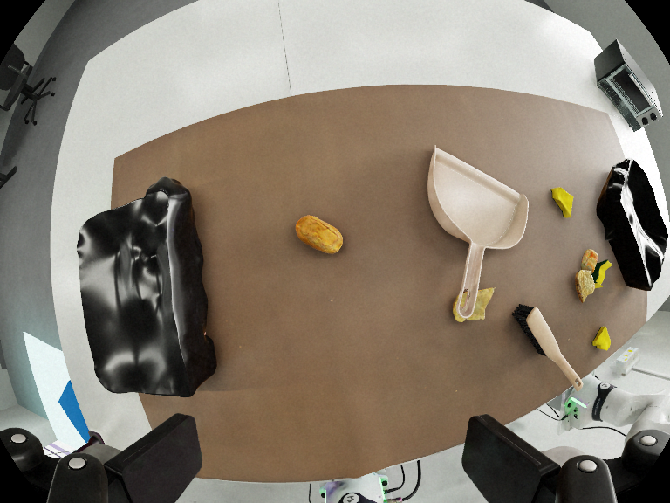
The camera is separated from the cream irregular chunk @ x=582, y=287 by 42.6 centimetres.
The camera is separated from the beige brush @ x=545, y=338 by 39.5 centimetres.
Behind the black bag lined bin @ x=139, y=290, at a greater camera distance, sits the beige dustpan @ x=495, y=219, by 9.7 centimetres.
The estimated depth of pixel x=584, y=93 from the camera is 50.7 centimetres.
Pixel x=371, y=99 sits 47.1 centimetres from the camera.
